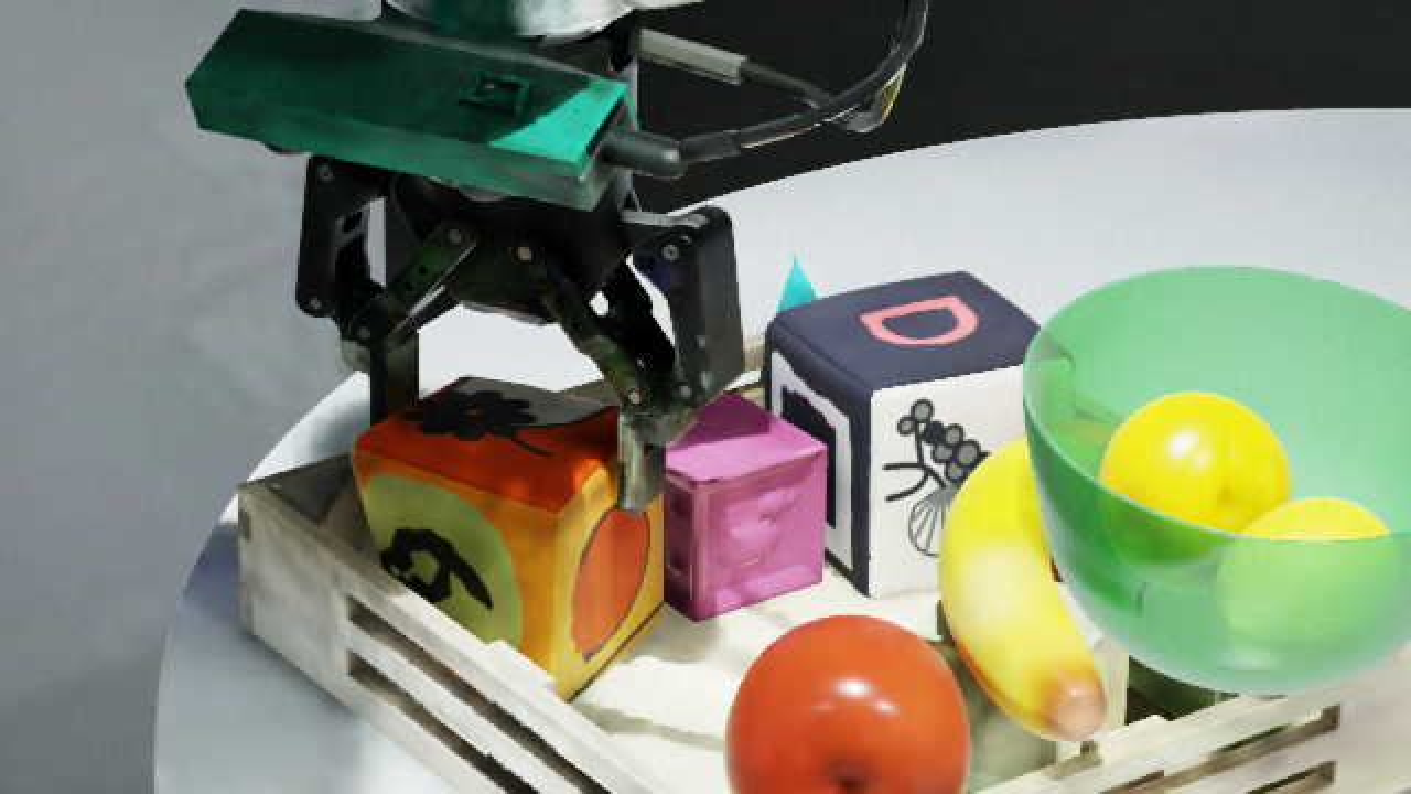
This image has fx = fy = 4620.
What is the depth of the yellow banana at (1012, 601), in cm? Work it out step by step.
True size ≈ 3.5 cm
Opposite edges: (948, 621), (1055, 588)
Size in the image = sqrt((1055 - 948)^2 + (621 - 588)^2) = 112 px
Distance = focal length * true size / size in the image = 4620 * 3.5 / 112 = 144.4 cm
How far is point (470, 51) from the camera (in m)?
1.373
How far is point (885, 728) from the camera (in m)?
1.376
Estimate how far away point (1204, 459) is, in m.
1.430
